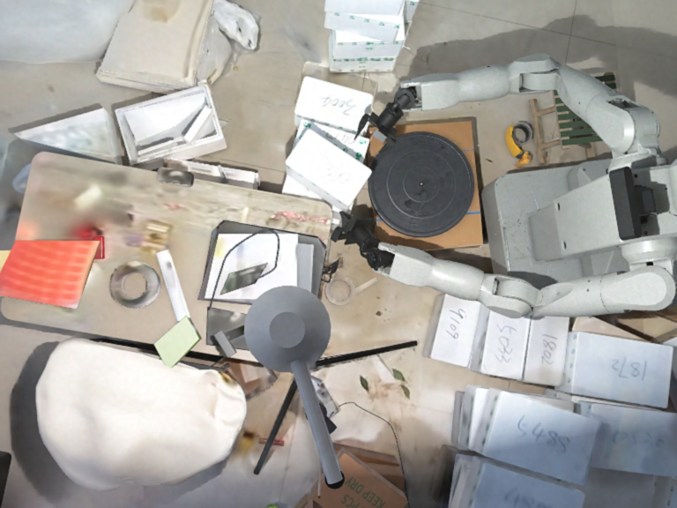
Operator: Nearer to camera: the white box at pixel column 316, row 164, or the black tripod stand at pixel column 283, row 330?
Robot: the black tripod stand
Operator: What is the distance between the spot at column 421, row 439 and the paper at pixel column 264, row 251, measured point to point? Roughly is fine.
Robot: 1.1 m
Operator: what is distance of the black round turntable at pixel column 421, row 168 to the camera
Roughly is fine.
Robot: 2.8 m
